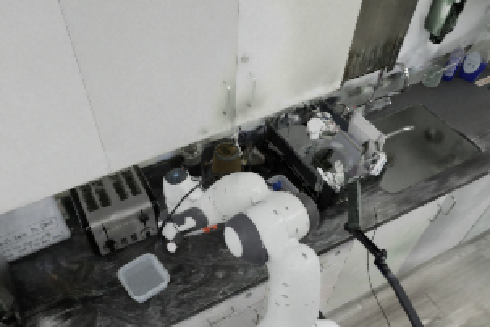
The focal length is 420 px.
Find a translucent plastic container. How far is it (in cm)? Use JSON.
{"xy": [149, 271], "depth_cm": 151.9}
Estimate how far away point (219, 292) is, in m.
1.456
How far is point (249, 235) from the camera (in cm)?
84.0
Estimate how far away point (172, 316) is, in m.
1.409
